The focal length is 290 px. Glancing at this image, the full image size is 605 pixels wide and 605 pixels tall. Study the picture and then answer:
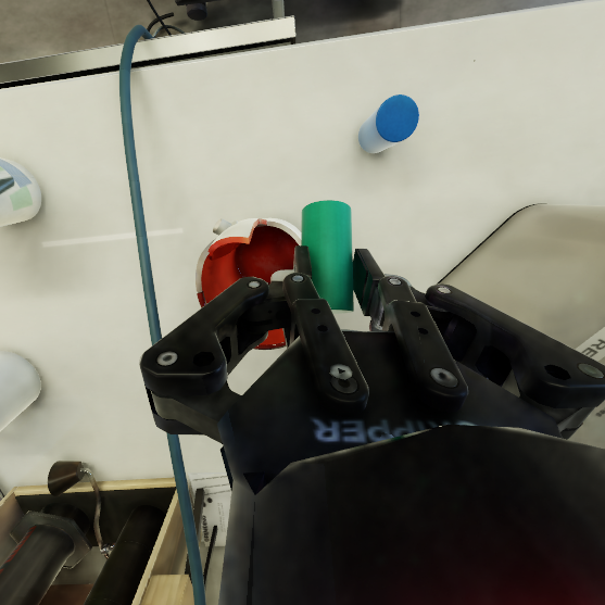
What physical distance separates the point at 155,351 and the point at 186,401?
0.65 inches

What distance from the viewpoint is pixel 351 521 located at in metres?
0.037

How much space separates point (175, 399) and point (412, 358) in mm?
65

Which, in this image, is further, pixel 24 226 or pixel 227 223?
pixel 24 226

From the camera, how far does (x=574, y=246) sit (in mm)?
214

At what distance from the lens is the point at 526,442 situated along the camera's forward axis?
4.3 centimetres

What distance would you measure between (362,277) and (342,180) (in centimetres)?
16.0

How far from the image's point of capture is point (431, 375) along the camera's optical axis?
77mm

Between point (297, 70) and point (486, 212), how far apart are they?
215 millimetres

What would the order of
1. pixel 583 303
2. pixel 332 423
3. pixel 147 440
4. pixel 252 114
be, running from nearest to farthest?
pixel 332 423 → pixel 583 303 → pixel 252 114 → pixel 147 440

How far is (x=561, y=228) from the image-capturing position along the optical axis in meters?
0.233

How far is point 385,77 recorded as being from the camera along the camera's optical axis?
0.244 m

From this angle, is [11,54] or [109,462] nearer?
[109,462]

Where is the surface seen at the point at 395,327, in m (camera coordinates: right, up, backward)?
(0.029, -0.007, -0.099)

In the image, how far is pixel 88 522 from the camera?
0.409 meters

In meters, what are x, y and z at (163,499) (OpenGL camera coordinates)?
(-0.193, -0.264, -0.399)

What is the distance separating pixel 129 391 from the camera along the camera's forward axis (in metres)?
0.349
